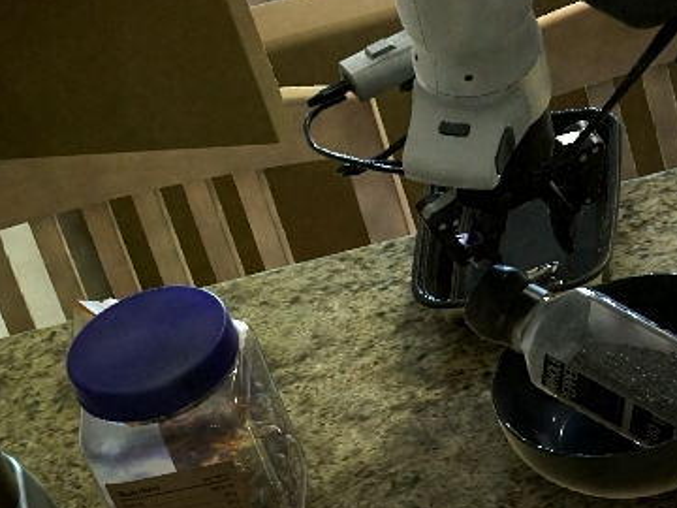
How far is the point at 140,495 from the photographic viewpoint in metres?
1.709

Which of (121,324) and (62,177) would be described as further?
(62,177)

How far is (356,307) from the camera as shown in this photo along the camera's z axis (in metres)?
1.966

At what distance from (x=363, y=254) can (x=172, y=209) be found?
1002 mm

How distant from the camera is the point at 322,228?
301.5 centimetres

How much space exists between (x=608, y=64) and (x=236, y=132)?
0.846 m

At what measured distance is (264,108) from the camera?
1.271 m

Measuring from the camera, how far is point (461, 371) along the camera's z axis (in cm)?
186.6

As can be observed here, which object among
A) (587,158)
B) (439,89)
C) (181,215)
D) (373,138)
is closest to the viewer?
(439,89)

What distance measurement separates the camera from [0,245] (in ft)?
7.167

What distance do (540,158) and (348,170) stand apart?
13.6cm

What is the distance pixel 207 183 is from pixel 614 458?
616 millimetres

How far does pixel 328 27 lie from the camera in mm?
2865

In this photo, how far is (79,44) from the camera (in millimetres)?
1281

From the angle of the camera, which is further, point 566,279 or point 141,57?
point 566,279

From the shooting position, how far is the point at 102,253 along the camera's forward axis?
2193mm

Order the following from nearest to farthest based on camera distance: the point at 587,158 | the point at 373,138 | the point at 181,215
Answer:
the point at 587,158 < the point at 373,138 < the point at 181,215

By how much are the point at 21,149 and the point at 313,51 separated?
1.549 meters

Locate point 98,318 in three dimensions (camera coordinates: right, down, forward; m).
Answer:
(-0.161, 0.043, 1.740)

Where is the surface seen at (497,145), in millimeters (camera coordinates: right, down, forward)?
(104, -71, 1688)

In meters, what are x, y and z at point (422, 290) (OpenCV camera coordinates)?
(0.061, 0.027, 1.892)

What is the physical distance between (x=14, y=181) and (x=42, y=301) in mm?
730

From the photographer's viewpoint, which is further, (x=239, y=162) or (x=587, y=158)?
(x=239, y=162)
